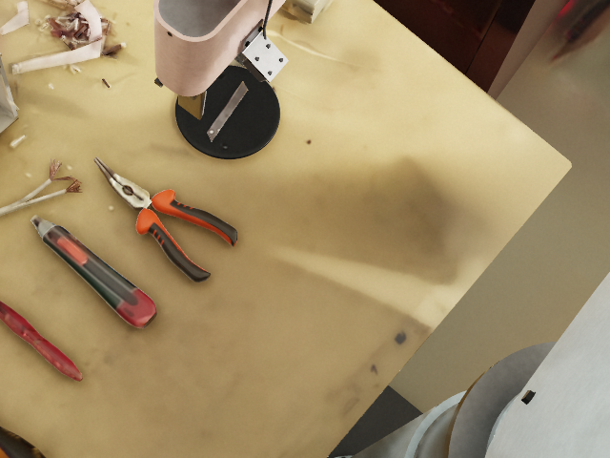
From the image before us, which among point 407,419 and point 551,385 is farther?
point 407,419

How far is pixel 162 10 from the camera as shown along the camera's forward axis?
629 millimetres

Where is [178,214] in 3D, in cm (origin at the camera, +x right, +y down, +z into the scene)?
(-12.1, -1.4, 83.8)

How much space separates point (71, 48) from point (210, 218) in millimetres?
238

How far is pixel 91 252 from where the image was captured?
0.812 m

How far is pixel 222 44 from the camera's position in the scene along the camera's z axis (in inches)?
26.20

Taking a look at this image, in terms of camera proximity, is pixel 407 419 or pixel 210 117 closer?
pixel 210 117

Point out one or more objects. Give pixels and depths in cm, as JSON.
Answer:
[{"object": "small red screwdriver", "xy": [6, 316], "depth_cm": 78.3}, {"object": "pale pink strips", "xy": [61, 57], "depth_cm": 88.7}]

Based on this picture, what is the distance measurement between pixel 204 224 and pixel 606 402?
23.09 inches

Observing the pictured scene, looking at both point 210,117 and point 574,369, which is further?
point 210,117

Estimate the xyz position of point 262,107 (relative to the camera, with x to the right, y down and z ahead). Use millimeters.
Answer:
(-44, -125, 898)

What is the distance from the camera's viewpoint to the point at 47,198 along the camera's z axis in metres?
0.838

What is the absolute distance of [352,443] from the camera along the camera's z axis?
1495 millimetres

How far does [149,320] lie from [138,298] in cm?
2.3

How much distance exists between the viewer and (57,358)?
776 millimetres

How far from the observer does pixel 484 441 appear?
0.586m

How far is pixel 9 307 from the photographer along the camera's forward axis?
2.588 ft
